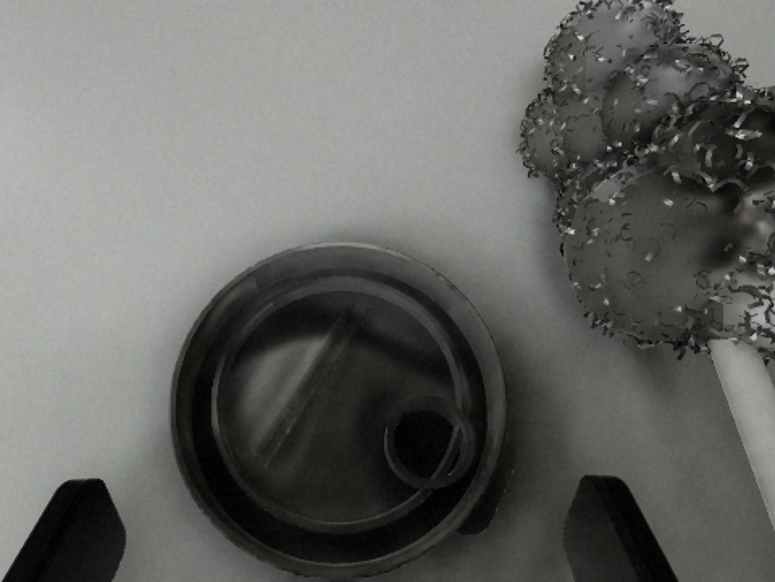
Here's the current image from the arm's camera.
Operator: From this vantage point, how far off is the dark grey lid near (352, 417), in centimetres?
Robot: 12.4 centimetres
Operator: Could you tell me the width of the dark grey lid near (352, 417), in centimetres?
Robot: 8.2 centimetres
